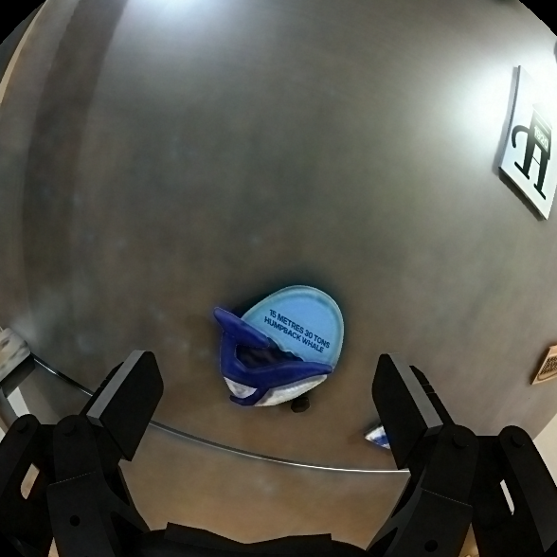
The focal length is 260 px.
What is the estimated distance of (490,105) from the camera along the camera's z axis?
0.079m

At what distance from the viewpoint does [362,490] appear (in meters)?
0.197

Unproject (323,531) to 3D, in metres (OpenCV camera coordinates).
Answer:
(0.070, 0.399, 0.259)

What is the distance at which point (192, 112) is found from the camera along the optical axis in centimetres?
9.0

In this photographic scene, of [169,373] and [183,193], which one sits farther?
[169,373]

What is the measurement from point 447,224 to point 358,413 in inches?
4.85

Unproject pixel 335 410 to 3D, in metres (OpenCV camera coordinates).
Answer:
(0.036, 0.082, 0.142)

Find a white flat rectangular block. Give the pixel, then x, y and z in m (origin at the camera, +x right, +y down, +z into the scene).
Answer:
(524, 138), at (0.134, -0.079, 0.079)

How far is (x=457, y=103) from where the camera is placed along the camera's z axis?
0.269ft

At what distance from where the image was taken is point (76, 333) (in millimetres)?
130

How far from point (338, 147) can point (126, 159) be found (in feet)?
0.312

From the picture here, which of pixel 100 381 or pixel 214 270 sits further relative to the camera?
pixel 100 381

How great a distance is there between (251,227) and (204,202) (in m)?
0.023

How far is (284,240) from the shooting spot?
0.355ft

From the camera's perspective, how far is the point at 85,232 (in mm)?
108

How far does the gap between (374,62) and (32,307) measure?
25.3cm

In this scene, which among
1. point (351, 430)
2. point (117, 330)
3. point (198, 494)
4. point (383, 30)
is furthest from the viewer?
point (198, 494)

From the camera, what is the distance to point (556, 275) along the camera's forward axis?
0.108 m
